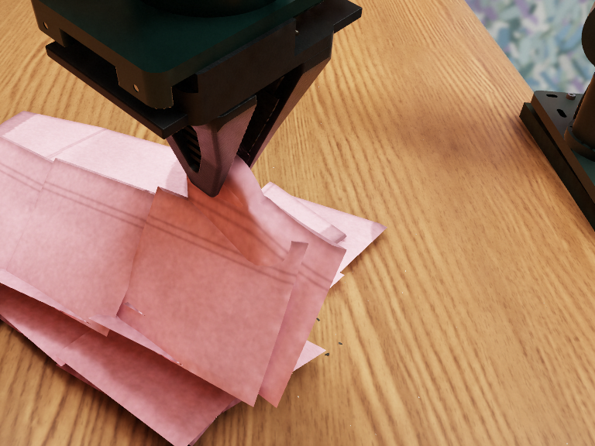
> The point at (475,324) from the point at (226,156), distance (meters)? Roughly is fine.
I'd say 0.24 m.
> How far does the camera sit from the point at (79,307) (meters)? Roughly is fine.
About 0.33 m from the camera.
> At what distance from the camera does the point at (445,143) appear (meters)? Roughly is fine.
Its depth is about 0.61 m.
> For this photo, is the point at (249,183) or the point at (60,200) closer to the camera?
Closer: the point at (249,183)
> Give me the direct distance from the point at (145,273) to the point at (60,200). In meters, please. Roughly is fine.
The distance is about 0.08 m.
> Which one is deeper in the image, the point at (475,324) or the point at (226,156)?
Looks like the point at (475,324).
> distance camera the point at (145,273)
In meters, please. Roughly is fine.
About 0.32 m from the camera.
